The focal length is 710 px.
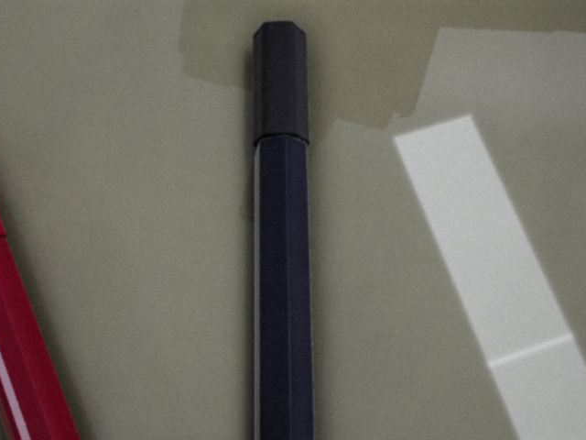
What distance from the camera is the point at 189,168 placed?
14.9 cm

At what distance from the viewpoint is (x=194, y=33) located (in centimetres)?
16.1

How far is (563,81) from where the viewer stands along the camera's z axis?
0.513ft

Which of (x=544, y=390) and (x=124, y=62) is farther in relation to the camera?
(x=124, y=62)

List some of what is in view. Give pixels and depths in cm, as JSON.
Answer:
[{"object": "black marker cap", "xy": [287, 94], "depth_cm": 14.2}]

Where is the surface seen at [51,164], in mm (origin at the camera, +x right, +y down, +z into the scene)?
(-50, -11, 150)

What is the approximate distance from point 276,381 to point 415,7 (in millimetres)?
91

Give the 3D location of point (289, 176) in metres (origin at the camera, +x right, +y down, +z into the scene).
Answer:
(-0.001, -0.008, 0.136)

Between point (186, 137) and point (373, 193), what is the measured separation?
1.62 inches

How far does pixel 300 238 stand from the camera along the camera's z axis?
0.134m

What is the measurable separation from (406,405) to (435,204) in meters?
0.041

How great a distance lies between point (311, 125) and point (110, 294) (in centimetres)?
5.4

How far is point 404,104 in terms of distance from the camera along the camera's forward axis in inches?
6.08

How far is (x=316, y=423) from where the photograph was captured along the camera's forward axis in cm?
13.2

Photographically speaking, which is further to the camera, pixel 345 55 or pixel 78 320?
pixel 345 55

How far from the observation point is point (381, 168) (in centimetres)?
14.9

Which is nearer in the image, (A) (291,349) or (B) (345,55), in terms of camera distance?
(A) (291,349)

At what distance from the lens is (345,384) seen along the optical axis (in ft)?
0.440
